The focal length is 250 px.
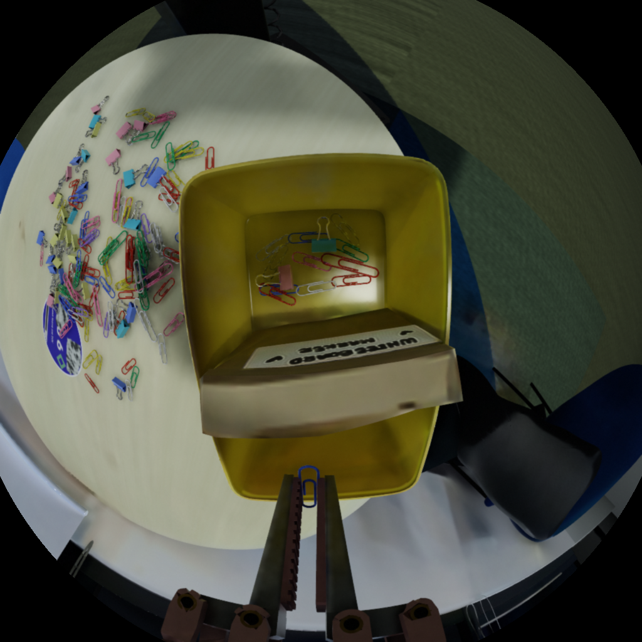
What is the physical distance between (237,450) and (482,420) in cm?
58.8

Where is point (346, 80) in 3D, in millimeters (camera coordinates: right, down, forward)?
(76, -716, 479)

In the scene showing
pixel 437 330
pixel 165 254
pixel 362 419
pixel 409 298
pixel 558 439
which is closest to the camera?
pixel 362 419

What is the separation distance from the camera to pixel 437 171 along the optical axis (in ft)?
0.307

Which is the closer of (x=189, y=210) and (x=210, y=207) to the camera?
(x=189, y=210)

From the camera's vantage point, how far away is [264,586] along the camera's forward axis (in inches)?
1.58

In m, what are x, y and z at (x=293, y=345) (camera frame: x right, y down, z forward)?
(-0.016, 0.014, 0.144)

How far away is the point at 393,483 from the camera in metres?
0.146

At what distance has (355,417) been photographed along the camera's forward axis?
97mm

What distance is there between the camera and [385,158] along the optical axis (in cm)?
9.3

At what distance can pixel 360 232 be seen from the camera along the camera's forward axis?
0.192 m

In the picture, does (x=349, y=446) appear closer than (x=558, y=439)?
Yes

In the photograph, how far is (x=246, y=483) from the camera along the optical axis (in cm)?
14.9

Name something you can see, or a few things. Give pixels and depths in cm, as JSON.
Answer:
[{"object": "brown cardboard box", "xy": [335, 377], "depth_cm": 10.1}, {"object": "yellow plastic box", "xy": [409, 211], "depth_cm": 13.9}]

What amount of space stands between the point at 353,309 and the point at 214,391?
135mm

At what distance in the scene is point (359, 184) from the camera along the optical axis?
0.427ft

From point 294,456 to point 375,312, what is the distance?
138 mm

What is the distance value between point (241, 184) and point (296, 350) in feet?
0.321
